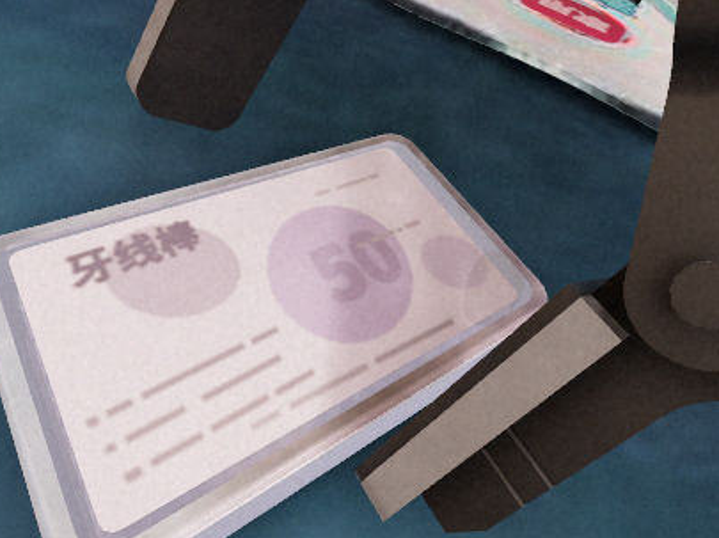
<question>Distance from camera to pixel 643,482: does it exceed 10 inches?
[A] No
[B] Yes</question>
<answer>A</answer>
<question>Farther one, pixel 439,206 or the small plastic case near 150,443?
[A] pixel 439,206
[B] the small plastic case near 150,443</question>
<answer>A</answer>
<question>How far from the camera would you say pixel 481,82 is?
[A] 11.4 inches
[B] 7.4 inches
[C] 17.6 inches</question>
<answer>B</answer>
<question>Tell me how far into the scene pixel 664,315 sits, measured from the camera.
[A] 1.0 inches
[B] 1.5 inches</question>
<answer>B</answer>
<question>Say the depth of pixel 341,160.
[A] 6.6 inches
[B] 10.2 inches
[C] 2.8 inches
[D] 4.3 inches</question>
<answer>D</answer>
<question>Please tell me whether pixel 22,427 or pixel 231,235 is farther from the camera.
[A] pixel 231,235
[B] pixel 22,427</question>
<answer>A</answer>
